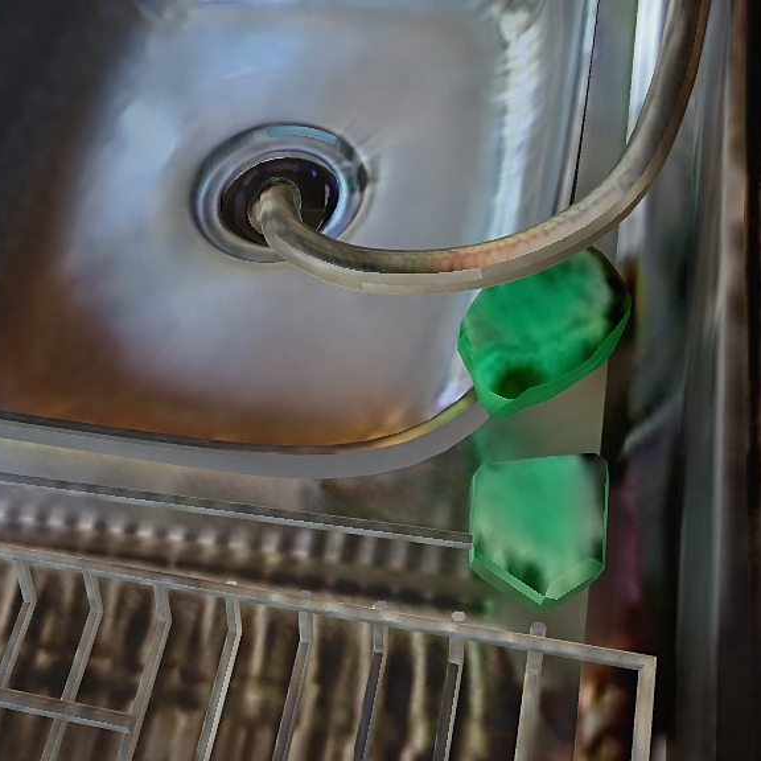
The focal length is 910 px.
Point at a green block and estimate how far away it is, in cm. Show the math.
Position in the image: (525, 538)
Edges: (539, 457), (539, 612)
Span in pixels = 612 - 457 = 155 px
Physical span ≈ 5.6 cm
Depth = focal length * physical span / span in pixels = 910 * 5.6 / 155 = 32.9 cm
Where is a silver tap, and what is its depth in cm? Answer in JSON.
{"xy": [607, 206], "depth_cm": 33.1}
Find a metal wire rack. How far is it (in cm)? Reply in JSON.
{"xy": [533, 644], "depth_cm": 30.0}
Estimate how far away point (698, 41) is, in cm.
35.4
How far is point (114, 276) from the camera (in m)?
0.578
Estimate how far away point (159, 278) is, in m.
0.575
